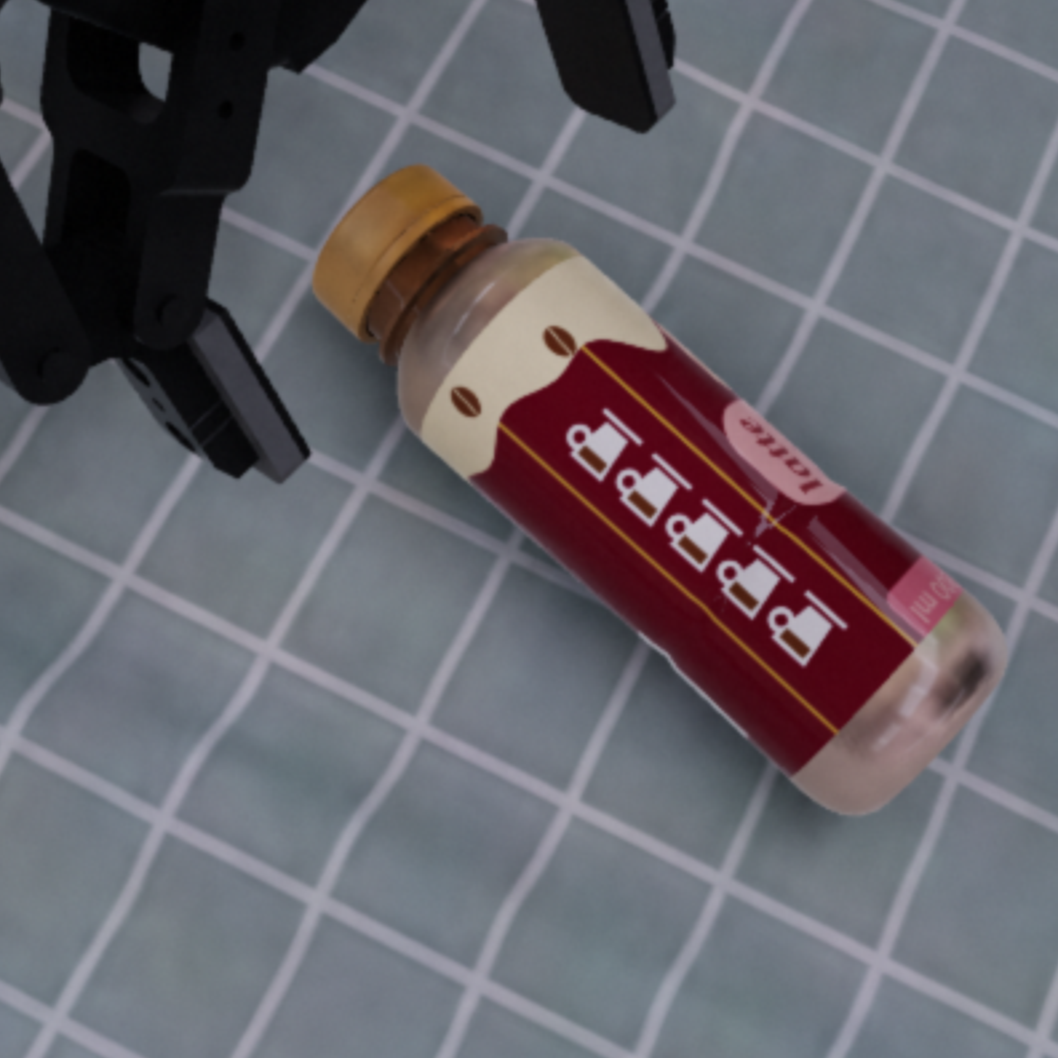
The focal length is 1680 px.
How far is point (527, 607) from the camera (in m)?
0.391
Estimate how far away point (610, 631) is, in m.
0.390
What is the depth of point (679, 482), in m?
0.346
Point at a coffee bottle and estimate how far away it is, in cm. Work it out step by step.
Position in the image: (522, 410)
Edges: (408, 252), (945, 747)
Size in the image = sqrt((945 - 408)^2 + (747 - 252)^2) = 730 px
True size: about 15.5 cm
Distance from the camera = focal length * true size / size in the image = 1680 * 15.5 / 730 = 35.7 cm
